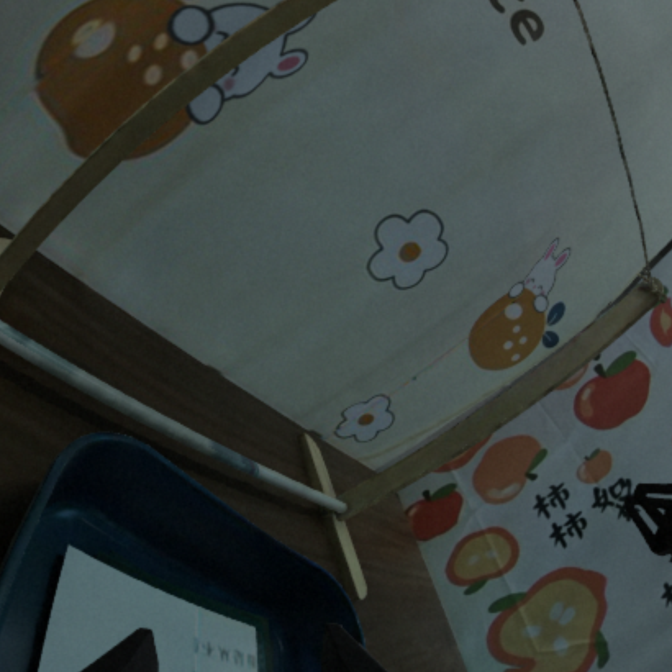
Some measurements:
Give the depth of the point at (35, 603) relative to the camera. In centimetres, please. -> About 14.0 centimetres
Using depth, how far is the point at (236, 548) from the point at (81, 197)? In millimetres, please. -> About 220 millimetres
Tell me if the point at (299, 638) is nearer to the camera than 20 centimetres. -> Nope
